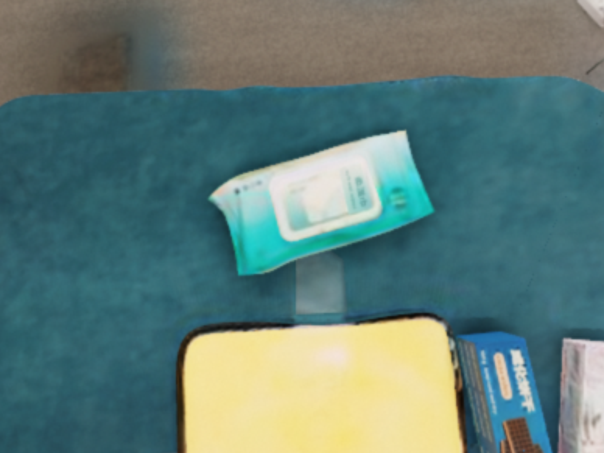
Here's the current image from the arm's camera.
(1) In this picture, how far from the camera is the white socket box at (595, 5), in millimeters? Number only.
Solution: 1234
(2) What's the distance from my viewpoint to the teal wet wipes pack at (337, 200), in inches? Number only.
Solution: 17.2
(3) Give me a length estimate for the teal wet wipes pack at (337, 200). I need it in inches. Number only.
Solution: 8.1
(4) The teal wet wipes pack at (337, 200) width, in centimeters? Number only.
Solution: 9.5
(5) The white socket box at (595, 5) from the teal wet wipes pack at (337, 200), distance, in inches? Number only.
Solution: 51.5
